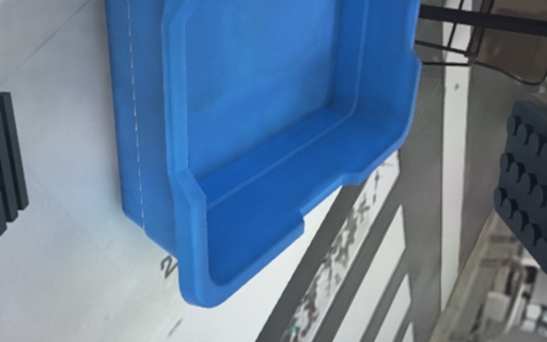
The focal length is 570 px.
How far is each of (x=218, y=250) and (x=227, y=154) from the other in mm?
102

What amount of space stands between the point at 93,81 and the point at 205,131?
0.346 feet

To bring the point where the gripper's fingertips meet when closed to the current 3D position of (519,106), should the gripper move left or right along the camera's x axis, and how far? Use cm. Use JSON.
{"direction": "right", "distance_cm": 3.9}

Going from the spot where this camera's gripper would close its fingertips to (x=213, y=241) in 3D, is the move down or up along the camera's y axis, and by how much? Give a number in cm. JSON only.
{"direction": "down", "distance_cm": 5.0}

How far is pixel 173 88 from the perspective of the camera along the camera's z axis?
241mm

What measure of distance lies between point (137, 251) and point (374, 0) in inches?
11.60

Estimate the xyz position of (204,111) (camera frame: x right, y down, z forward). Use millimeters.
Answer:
(-46, -39, 377)

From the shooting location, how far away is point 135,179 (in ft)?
1.012

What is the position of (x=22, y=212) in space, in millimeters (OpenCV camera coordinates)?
(-122, 20, 276)

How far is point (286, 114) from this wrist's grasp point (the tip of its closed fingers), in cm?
37.7

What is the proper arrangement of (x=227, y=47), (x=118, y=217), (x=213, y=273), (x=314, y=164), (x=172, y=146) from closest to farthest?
(x=172, y=146) < (x=213, y=273) < (x=118, y=217) < (x=227, y=47) < (x=314, y=164)

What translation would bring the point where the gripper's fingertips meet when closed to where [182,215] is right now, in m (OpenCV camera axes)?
(-0.040, 0.029, 0.161)

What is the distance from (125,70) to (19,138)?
0.196 feet

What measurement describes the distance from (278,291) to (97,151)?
12.10 inches

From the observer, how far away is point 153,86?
0.267 m

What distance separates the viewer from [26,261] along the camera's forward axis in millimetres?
286

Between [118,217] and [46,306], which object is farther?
[118,217]

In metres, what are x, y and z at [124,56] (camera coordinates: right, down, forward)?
(-0.074, -0.057, 0.280)

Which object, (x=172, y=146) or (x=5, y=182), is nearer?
(x=5, y=182)

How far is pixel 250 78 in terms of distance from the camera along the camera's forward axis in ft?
1.358

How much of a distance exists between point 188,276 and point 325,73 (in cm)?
29.3

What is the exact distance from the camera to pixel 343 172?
443mm

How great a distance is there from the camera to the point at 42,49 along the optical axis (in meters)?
0.261

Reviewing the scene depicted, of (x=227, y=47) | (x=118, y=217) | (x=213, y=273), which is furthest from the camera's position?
(x=227, y=47)

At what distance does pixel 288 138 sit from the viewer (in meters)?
0.465

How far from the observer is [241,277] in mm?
320

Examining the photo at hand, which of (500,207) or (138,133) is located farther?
(138,133)
